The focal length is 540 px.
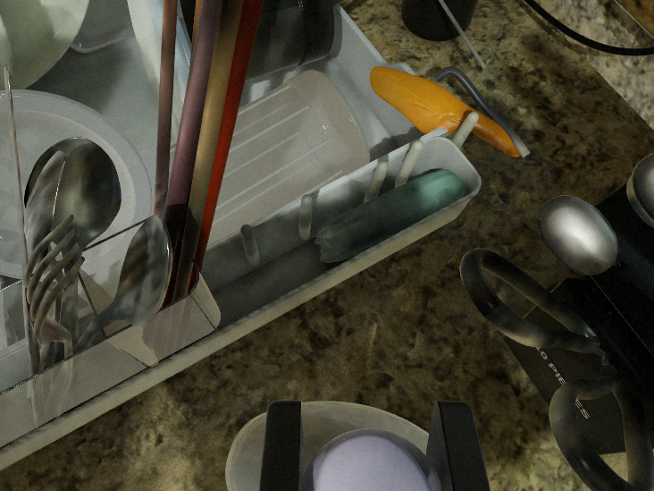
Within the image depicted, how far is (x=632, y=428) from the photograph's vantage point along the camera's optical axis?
0.233 metres

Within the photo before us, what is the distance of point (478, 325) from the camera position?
40.5cm

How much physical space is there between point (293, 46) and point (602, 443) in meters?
0.318

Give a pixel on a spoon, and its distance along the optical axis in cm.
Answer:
(134, 283), 24.1 cm

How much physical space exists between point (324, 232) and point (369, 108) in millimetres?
161

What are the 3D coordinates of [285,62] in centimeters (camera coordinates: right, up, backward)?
(-2.9, 12.6, -37.5)

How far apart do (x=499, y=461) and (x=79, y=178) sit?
12.28 inches

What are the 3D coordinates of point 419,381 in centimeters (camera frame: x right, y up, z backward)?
(6.6, -9.7, -38.8)

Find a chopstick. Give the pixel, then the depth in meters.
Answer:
(178, 197), 0.229 meters

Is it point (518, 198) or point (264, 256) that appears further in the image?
point (518, 198)

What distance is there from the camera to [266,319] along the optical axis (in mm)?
345

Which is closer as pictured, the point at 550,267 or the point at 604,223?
the point at 604,223

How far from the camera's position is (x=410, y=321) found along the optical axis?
1.333 ft

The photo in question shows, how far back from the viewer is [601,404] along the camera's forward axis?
1.010 feet

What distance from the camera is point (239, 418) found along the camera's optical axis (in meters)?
0.379

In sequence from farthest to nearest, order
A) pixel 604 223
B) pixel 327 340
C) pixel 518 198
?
pixel 518 198, pixel 327 340, pixel 604 223

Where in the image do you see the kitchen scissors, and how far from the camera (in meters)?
[520, 328], 0.206 meters

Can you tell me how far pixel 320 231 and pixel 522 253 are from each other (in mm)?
176

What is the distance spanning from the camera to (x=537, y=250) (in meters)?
0.429

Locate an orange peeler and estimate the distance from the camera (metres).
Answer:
(447, 108), 0.361 metres

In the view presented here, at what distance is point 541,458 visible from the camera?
14.43 inches
